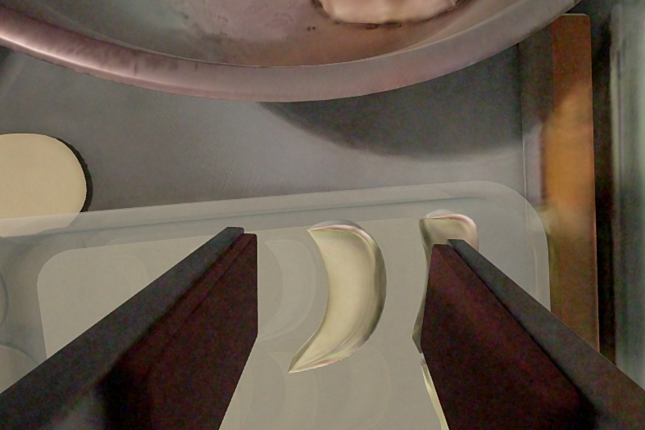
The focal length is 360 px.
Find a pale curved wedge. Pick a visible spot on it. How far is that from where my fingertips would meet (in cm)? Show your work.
Where the fingertips would meet: pixel (341, 291), depth ≈ 7.4 cm
Pale curved wedge: pixel (342, 246), depth ≈ 13.8 cm
Ahead = object depth − fingertip depth = 13.8 − 7.4 = 6.4 cm
Right of the fingertips ≈ 0.2 cm
Down from the fingertips ≈ -0.5 cm
Distance = √(ahead² + right² + down²) = √(6.4² + 0.2² + (-0.5)²) = 6.4 cm
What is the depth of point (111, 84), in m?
0.183
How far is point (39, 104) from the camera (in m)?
0.178
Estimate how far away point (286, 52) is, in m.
0.175
